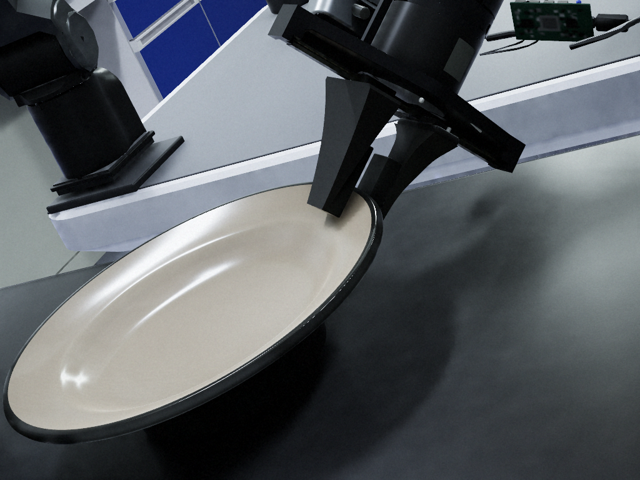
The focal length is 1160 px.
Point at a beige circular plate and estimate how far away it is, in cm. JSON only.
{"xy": [139, 328], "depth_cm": 69.0}
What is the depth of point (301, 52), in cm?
63.2
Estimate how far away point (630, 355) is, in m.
0.52
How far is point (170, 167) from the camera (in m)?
1.11
